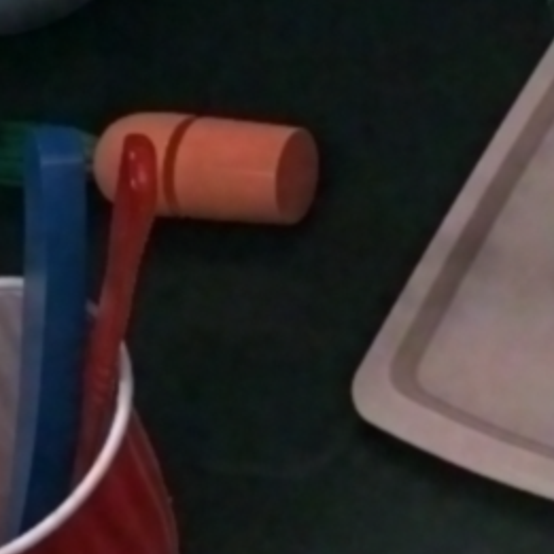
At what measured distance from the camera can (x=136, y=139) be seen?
0.486m

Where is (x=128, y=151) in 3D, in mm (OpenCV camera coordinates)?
(-37, -31, 483)

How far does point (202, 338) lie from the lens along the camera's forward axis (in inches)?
26.40

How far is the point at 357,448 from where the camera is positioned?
2.041ft

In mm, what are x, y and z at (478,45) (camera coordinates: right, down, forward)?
(75, -86, 717)

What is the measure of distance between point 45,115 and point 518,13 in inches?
7.54

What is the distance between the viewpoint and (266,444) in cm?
63.4

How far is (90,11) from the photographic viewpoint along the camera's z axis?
797 mm

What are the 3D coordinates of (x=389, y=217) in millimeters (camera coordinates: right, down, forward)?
(40, -21, 679)

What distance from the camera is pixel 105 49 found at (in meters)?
0.780

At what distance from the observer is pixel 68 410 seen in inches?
21.10

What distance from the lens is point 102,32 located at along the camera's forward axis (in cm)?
78.7

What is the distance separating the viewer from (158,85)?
757 millimetres
